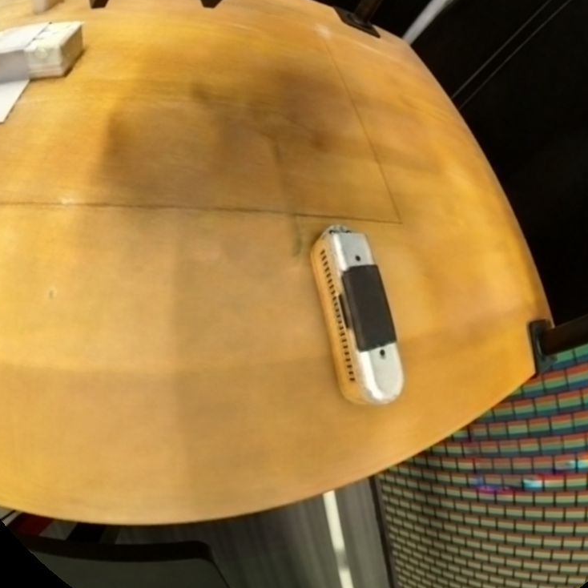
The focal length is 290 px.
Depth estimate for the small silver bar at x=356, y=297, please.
Approximately 0.121 m
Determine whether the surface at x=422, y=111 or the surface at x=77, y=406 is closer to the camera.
The surface at x=77, y=406
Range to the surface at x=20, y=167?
Approximately 0.100 m
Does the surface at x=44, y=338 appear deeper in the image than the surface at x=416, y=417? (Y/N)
N
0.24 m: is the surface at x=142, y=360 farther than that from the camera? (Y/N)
N
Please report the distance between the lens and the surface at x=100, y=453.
Approximately 0.088 m
